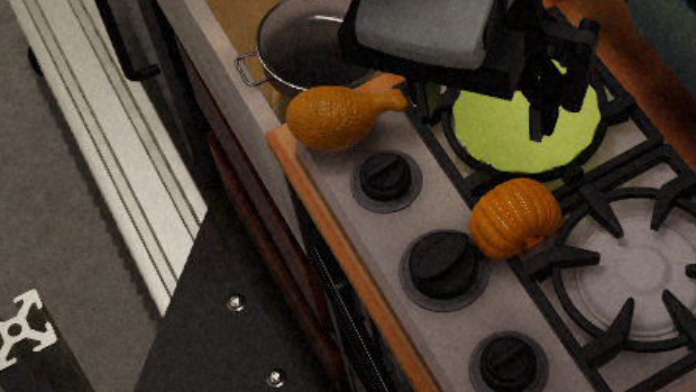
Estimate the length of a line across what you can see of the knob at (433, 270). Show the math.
True span ≈ 6.3 cm
Edges: (398, 270), (489, 270)
Span in pixels = 489 − 398 = 91 px
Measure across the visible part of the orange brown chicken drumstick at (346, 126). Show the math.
True span ≈ 4.4 cm
Edges: (346, 87), (346, 148)
Span in pixels = 148 − 87 = 61 px
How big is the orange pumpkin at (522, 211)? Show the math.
True span ≈ 6.3 cm
Edges: (476, 246), (549, 191)
Span in pixels = √((549 − 476)² + (246 − 191)²) = 91 px
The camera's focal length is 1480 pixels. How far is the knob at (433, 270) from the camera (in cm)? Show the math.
Depth = focal length × true span / span in pixels = 1480 × 6.3 / 91 = 102.5 cm
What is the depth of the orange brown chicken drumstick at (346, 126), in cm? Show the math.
Depth = focal length × true span / span in pixels = 1480 × 4.4 / 61 = 106.8 cm
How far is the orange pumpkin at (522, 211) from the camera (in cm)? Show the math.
Depth = focal length × true span / span in pixels = 1480 × 6.3 / 91 = 102.5 cm
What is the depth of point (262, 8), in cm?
132.9
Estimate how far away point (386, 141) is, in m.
1.09
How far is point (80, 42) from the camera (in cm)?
173.0
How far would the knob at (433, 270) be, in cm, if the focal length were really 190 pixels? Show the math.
Depth = focal length × true span / span in pixels = 190 × 6.3 / 91 = 13.2 cm
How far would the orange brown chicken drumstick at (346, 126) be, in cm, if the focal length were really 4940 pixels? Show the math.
Depth = focal length × true span / span in pixels = 4940 × 4.4 / 61 = 356.3 cm
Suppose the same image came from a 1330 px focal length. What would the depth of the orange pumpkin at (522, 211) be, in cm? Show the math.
Depth = focal length × true span / span in pixels = 1330 × 6.3 / 91 = 92.1 cm
